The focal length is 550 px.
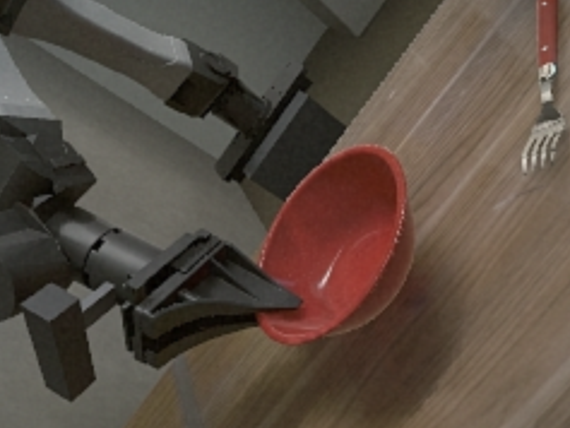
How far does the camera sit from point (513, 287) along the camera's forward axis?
0.359 metres

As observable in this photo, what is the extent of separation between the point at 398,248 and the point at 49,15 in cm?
46.9

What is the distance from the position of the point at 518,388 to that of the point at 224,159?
61.3 cm

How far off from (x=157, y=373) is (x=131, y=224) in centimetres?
65.7

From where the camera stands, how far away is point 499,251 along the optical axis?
0.384 meters

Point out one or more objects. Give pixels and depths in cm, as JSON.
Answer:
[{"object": "red bowl", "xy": [337, 263], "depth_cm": 46.8}, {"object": "fork", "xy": [549, 61], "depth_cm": 43.0}]

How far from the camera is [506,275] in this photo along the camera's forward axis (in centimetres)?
36.9

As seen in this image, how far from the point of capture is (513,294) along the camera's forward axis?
0.356 meters

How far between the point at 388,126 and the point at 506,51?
0.132 meters

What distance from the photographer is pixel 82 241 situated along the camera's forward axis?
0.438 meters

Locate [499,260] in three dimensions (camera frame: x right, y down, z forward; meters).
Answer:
(0.151, 0.034, 0.380)

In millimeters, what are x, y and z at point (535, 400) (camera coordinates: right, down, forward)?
(147, 110, 307)

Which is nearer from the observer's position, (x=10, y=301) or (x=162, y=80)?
(x=10, y=301)

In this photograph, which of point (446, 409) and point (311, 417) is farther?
point (311, 417)

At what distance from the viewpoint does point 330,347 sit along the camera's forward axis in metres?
0.472

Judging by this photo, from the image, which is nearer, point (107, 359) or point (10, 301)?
point (10, 301)

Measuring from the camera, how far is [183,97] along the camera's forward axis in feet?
2.474

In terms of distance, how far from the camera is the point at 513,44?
48.7 cm
